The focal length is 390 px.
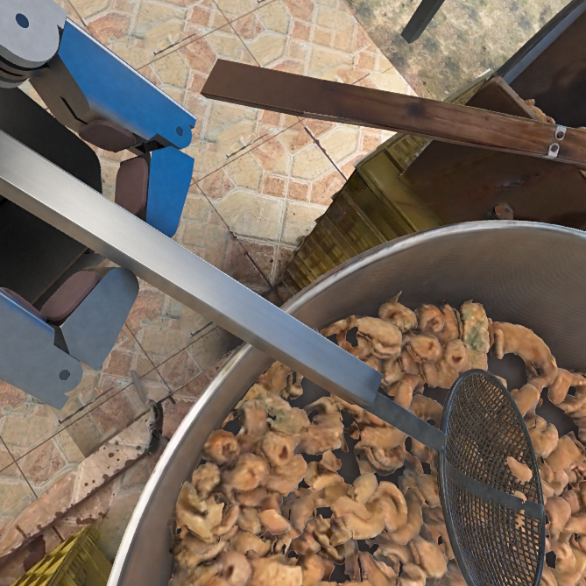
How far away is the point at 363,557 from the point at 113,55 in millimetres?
401

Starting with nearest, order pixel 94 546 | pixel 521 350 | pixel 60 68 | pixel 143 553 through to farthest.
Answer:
pixel 60 68 → pixel 143 553 → pixel 521 350 → pixel 94 546

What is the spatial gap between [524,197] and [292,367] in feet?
1.27

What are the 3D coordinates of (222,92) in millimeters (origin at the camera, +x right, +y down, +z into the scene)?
(-70, -186, 371)

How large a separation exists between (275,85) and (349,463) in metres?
0.38

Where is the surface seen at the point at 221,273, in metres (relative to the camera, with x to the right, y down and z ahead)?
(-0.040, -0.009, 0.205)

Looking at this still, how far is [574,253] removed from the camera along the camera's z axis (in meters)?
0.35

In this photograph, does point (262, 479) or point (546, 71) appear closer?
point (262, 479)

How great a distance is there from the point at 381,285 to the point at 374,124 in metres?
0.15

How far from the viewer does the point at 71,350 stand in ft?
0.56

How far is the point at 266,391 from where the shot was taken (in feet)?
1.17

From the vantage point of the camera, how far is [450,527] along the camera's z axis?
0.26 meters

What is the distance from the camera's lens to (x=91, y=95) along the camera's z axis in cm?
17.4

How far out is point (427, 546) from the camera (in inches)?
13.52

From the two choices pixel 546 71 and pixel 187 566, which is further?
pixel 546 71

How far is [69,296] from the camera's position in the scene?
17.8 cm

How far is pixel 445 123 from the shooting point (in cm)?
39.5

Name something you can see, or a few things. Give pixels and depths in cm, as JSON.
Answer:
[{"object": "long grey metal utensil", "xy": [49, 193], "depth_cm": 17.2}, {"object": "wire skimmer", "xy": [285, 85], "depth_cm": 37.7}]
